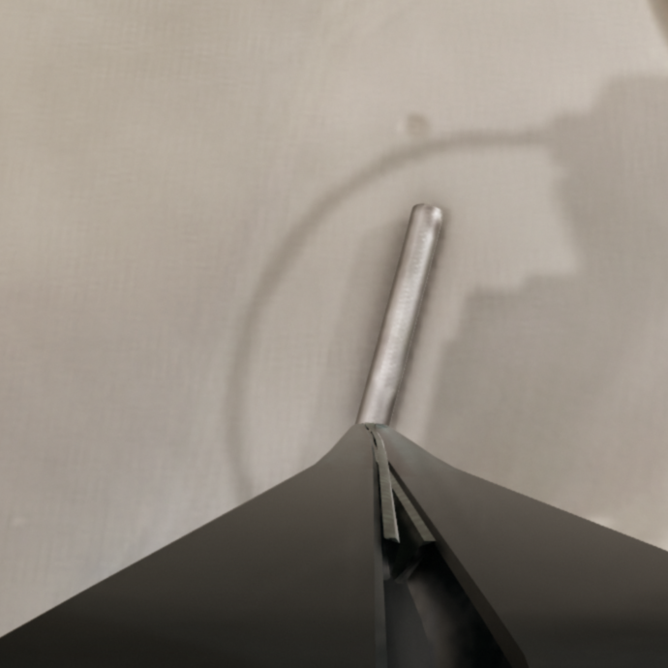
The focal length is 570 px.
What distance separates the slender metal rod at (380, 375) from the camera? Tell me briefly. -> 179 millimeters from the camera.
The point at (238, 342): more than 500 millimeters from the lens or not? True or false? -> False
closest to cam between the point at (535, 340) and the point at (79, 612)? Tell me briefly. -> Going with the point at (79, 612).
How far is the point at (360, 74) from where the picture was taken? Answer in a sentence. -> I'd estimate 208 millimeters.
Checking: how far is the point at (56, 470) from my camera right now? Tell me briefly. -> About 186 millimeters from the camera.
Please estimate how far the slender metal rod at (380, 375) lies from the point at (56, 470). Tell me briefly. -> Best guess: 109 millimeters.
